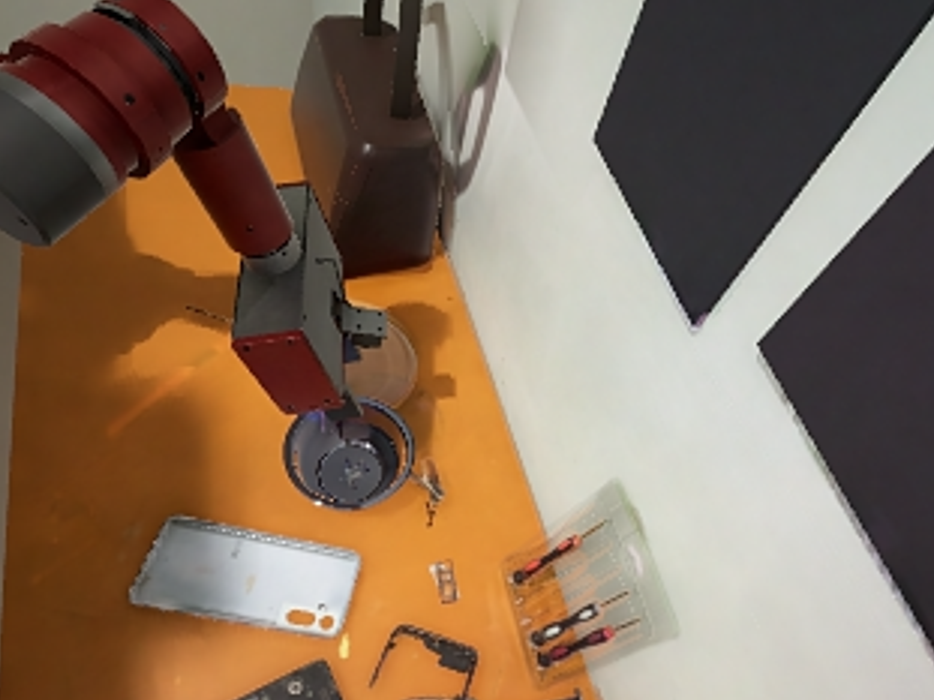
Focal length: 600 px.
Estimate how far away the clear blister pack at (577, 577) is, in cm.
49.7
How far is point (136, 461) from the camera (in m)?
0.551
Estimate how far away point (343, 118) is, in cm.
64.8
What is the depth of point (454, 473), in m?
0.635
